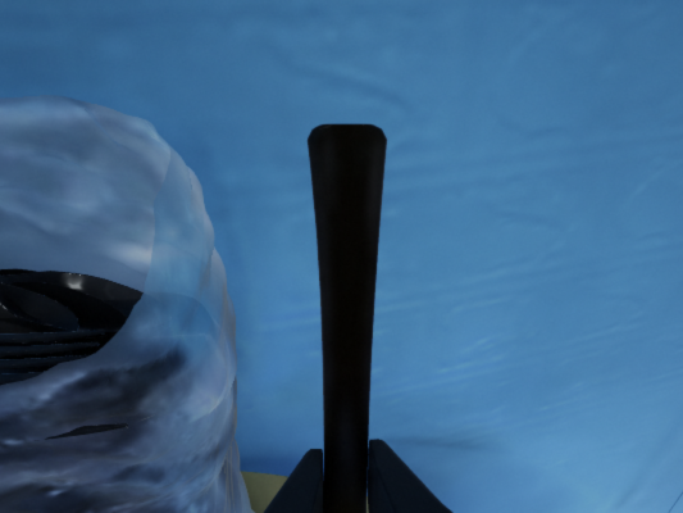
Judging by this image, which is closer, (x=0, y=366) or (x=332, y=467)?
(x=332, y=467)

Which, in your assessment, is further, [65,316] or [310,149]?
[65,316]

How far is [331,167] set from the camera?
0.082 meters

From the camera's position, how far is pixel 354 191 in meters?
0.083

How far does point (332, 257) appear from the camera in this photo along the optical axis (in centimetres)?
8.6

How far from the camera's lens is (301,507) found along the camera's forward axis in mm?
70

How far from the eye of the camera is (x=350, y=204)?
83 millimetres

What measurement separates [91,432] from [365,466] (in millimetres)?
71

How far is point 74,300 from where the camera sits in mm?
155

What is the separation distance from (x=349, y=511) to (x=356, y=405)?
2.6 centimetres

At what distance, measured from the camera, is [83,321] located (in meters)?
0.154

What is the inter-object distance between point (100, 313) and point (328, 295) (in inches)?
4.13

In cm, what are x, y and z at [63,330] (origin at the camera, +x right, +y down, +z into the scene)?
(-8.4, 2.2, 14.2)

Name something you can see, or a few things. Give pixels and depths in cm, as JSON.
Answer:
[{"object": "black plastic utensil", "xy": [341, 258], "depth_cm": 8.6}]

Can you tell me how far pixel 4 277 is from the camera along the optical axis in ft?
0.483

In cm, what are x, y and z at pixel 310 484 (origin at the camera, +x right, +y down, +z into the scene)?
(-0.5, 3.8, 7.9)

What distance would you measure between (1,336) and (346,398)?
101mm

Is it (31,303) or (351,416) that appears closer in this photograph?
(351,416)
